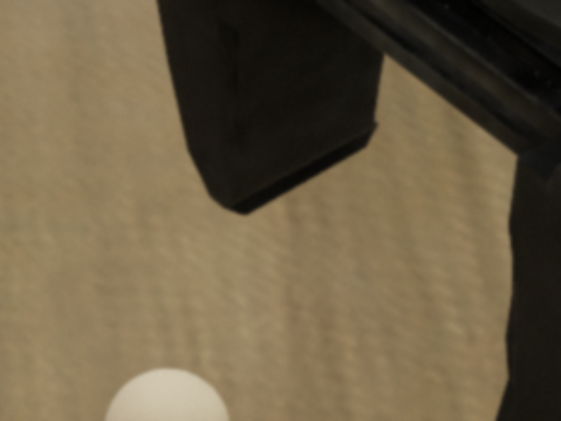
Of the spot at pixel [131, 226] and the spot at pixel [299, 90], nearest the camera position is the spot at pixel [299, 90].
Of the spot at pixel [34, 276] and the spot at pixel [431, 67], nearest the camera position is the spot at pixel [431, 67].
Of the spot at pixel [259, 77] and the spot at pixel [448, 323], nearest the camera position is the spot at pixel [259, 77].
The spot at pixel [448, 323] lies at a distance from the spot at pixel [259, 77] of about 24.0 centimetres.
